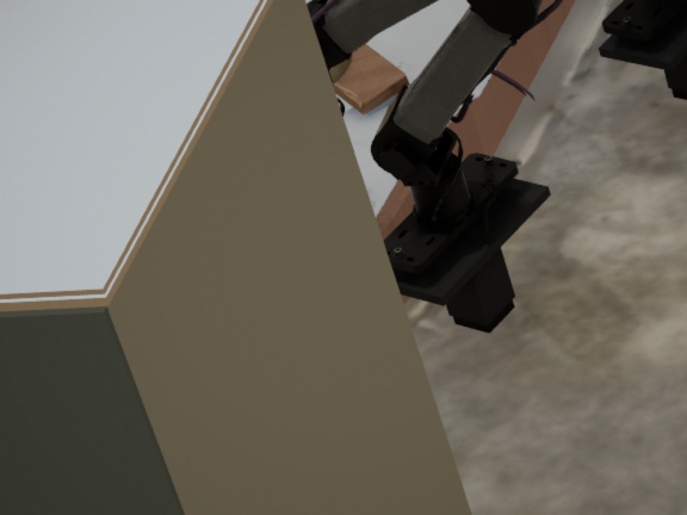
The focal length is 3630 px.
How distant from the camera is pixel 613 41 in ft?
14.21

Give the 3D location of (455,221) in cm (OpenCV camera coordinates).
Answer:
(12.5, -4.1, 406.2)

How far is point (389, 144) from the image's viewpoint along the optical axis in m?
4.00

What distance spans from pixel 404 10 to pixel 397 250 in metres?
0.30

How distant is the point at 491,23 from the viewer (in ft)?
12.61

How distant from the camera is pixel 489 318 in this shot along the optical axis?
413.3 cm

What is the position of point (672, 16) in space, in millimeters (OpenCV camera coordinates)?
(389, -286, 4298)

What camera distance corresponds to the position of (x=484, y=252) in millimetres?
4061

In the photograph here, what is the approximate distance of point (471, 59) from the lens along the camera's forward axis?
153.91 inches

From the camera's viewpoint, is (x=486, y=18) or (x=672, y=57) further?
(x=672, y=57)

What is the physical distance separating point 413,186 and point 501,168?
128mm

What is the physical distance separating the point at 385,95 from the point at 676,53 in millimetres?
356

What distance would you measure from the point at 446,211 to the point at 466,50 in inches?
9.07

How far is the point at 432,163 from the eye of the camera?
404.0 cm

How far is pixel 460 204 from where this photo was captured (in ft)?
13.32

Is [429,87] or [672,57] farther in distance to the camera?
[672,57]

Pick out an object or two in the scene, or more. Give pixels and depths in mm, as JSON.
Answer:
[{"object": "small wooden block", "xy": [367, 82], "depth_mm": 4372}]
